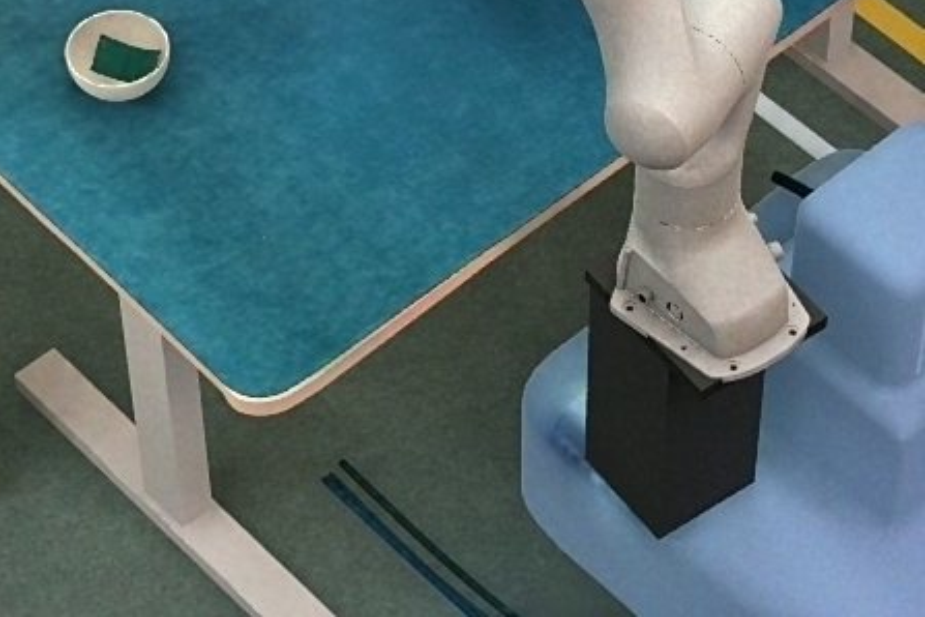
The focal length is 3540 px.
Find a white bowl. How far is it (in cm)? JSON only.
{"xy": [87, 34], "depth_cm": 406.4}
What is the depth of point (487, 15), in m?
4.108
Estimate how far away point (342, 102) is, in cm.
403.1
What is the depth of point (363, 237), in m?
3.899
